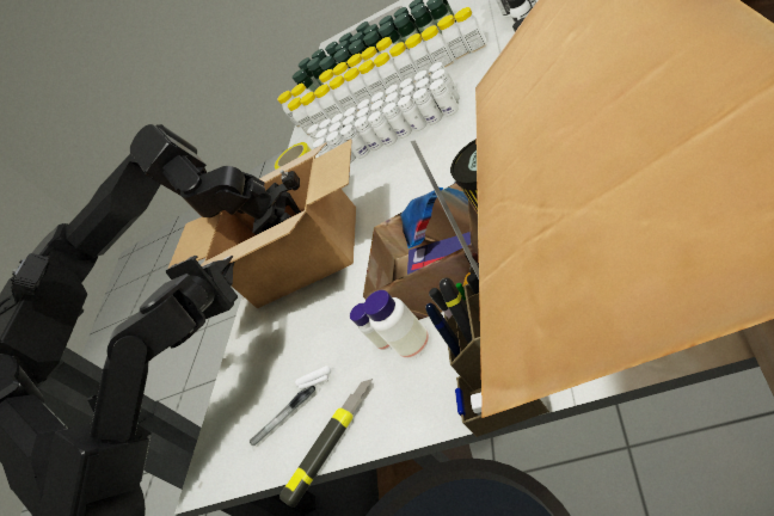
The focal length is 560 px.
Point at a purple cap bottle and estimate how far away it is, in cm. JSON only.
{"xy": [397, 333], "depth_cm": 82.1}
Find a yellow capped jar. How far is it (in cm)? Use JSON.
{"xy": [450, 38], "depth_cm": 143.3}
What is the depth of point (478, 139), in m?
0.62
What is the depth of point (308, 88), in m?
1.73
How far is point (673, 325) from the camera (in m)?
0.29
